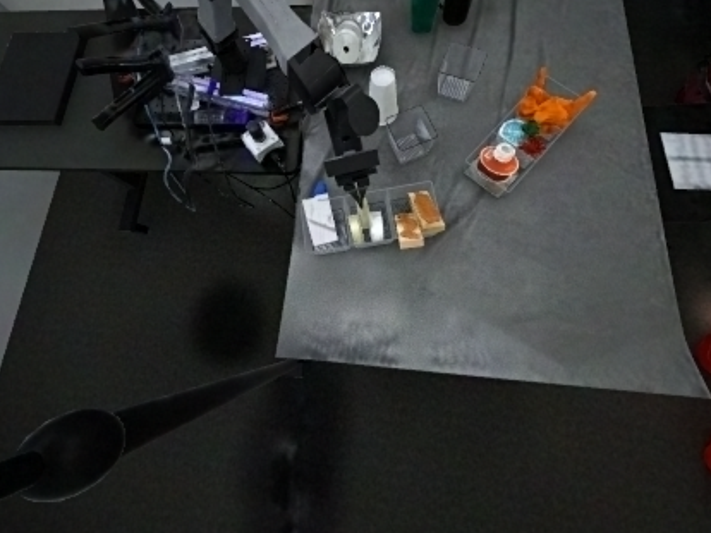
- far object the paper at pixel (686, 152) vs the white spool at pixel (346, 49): The paper.
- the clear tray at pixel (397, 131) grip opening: 11.2 centimetres.
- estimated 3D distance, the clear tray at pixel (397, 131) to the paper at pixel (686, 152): 110.5 centimetres.
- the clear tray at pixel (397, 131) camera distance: 73.4 centimetres.
